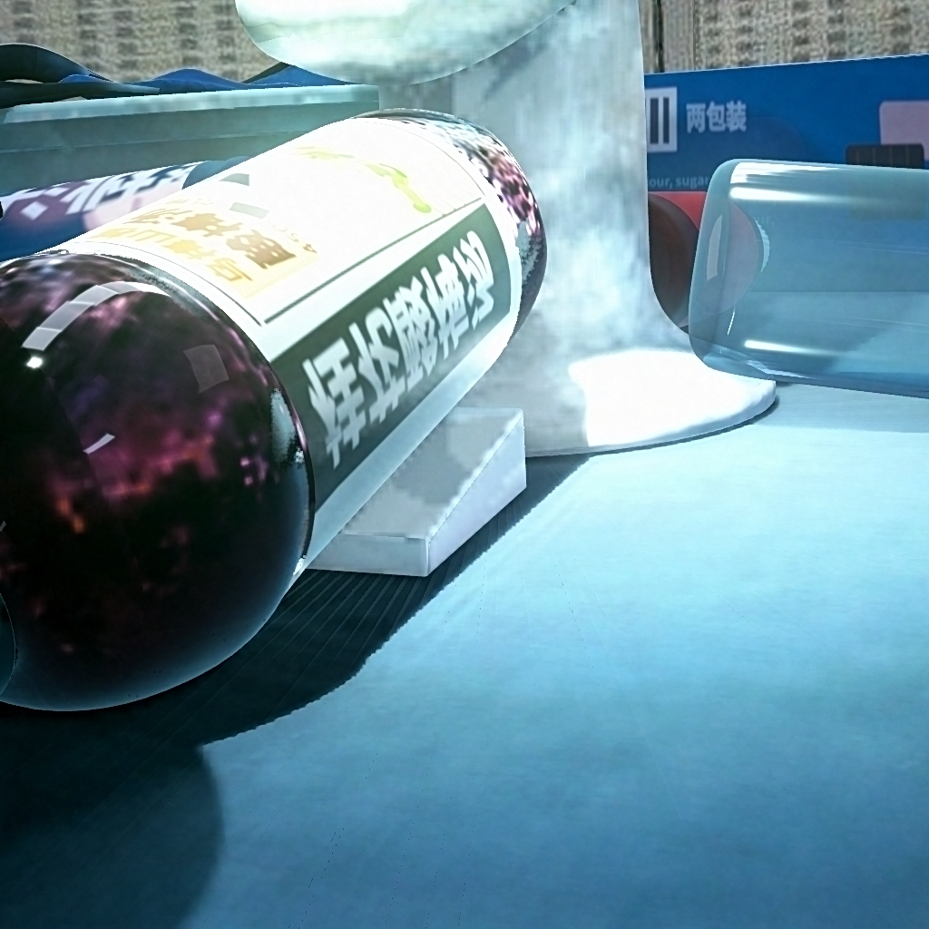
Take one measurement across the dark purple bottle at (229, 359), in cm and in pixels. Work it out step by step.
Actual span ≈ 6.3 cm
Edges: (162, 198), (313, 558)
Span in the image = √((313 - 162)² + (558 - 198)²) = 390 px
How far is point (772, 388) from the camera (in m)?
0.35
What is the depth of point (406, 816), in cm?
15.7
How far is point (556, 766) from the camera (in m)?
0.17
